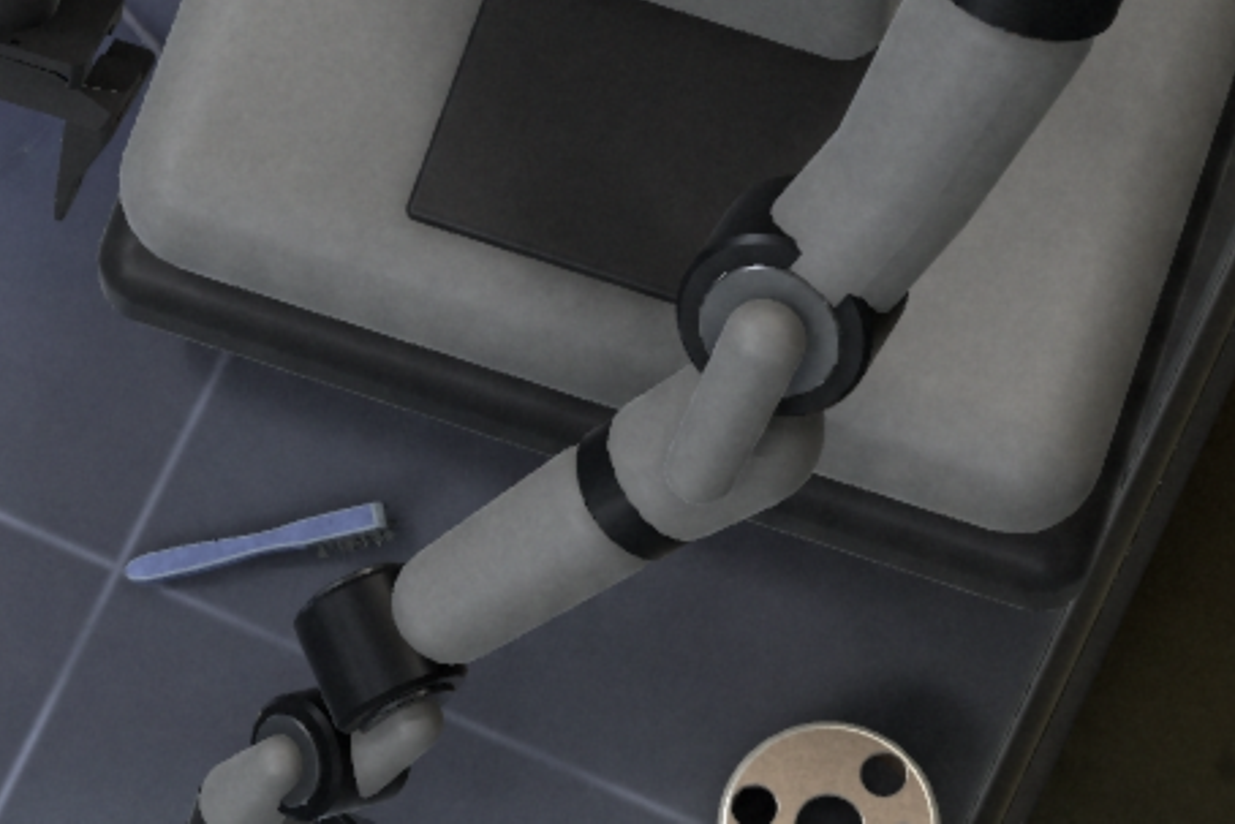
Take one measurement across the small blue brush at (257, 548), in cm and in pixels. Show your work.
Actual size ≈ 12.9 cm
Edge pixels: (127, 576), (394, 520)
Apparent size = √((394 − 127)² + (576 − 520)²) = 273 px
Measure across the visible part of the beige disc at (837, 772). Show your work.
Actual size ≈ 8.8 cm
Edge pixels: (734, 772), (922, 772)
Apparent size = 922 − 734 = 188 px
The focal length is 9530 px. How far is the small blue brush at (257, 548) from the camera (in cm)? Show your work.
Depth = focal length × actual size ÷ apparent size = 9530 × 12.9 ÷ 273 = 450.3 cm
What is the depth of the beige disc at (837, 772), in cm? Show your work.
Depth = focal length × actual size ÷ apparent size = 9530 × 8.8 ÷ 188 = 446.1 cm
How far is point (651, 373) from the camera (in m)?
4.363
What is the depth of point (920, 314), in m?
4.358
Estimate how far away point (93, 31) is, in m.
4.033
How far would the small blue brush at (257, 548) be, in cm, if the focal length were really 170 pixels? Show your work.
Depth = focal length × actual size ÷ apparent size = 170 × 12.9 ÷ 273 = 8.0 cm
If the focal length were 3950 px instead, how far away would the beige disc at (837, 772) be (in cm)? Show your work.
Depth = focal length × actual size ÷ apparent size = 3950 × 8.8 ÷ 188 = 184.9 cm
